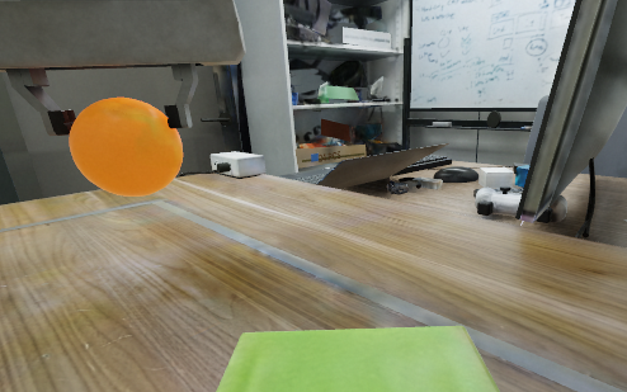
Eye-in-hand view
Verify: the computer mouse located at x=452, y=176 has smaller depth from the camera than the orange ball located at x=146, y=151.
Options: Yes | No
No
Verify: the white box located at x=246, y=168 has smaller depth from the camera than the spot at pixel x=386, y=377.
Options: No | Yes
No
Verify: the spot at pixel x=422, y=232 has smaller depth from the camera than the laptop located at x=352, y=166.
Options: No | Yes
Yes
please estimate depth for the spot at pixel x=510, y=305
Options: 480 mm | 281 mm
281 mm
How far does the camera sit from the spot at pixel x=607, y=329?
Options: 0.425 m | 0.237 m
0.237 m
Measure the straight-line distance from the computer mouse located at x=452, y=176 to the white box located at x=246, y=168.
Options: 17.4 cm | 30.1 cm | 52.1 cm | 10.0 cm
52.1 cm
